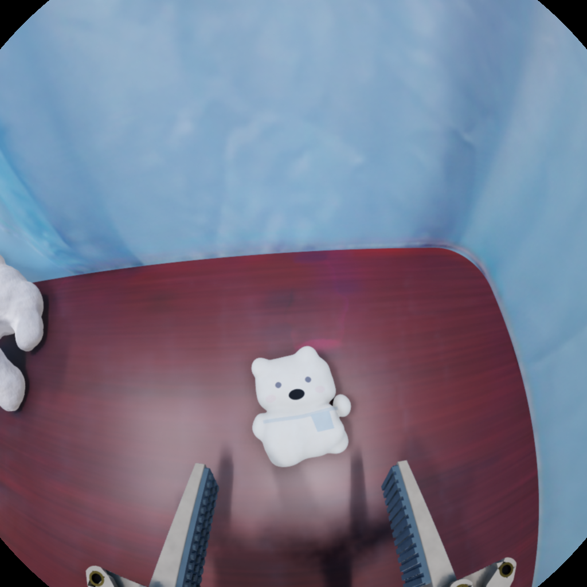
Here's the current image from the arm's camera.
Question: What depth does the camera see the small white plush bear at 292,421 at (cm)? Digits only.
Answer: 13.8

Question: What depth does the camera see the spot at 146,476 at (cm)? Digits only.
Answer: 13.3

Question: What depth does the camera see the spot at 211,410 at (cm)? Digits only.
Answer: 16.3

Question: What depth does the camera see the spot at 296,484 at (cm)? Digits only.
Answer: 13.8

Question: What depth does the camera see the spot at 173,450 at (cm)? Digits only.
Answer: 14.6

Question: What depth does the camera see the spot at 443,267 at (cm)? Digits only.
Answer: 22.7

